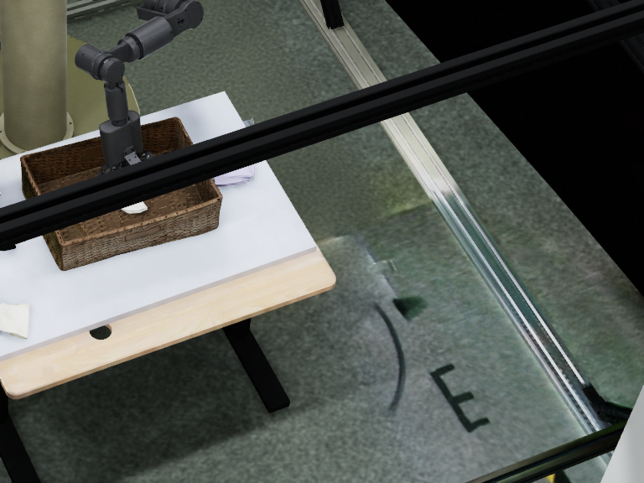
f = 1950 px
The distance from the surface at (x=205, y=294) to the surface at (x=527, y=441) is 1.04 meters.
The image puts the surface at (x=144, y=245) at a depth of 4.41 meters.
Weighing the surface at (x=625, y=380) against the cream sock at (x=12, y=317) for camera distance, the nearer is the cream sock at (x=12, y=317).
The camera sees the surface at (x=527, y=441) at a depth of 4.94 meters.
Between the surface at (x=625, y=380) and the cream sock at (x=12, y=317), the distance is 1.70 meters.
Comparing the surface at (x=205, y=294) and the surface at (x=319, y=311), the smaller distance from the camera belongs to the surface at (x=205, y=294).
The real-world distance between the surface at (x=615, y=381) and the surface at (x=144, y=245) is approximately 1.39 meters.
